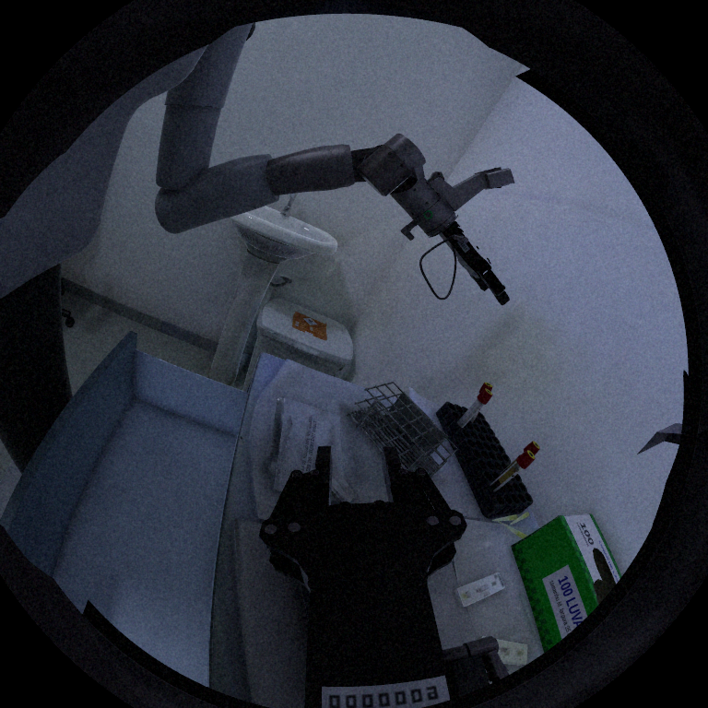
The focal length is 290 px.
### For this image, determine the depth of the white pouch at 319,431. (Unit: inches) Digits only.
10.3

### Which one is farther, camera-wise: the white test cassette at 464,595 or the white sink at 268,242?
white sink

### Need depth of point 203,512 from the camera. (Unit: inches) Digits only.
9.9

